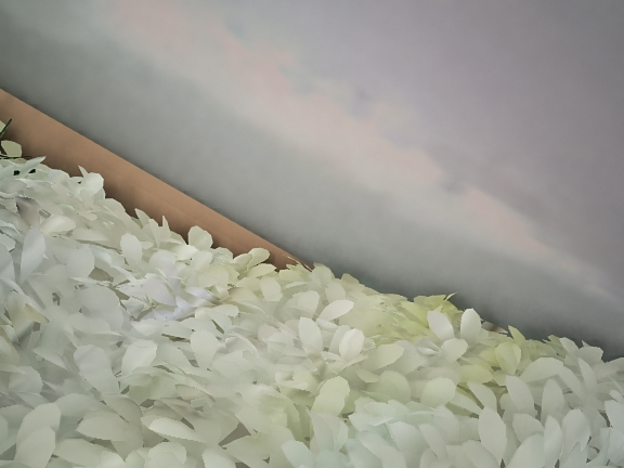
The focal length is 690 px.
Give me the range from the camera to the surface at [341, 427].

~149 mm

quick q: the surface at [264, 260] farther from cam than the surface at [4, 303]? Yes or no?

yes

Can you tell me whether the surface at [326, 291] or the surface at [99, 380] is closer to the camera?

the surface at [99, 380]

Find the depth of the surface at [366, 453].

~140 mm

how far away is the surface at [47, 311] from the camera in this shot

~169 mm

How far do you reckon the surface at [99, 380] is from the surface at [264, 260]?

~117 mm

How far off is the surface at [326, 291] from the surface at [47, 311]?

~92 mm

